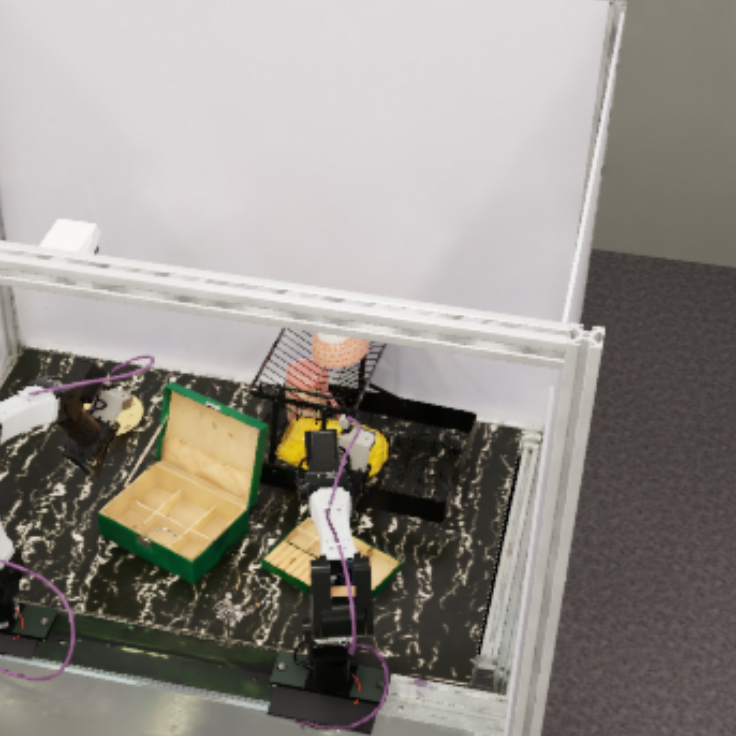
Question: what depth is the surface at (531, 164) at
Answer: around 2.82 metres

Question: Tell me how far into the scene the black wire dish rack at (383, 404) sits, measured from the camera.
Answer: around 3.11 metres

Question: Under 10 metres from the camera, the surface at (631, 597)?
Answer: yes

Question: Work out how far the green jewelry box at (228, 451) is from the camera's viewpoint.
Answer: around 2.86 metres

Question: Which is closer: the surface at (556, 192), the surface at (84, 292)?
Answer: the surface at (84, 292)

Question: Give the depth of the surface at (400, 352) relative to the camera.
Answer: around 3.15 metres

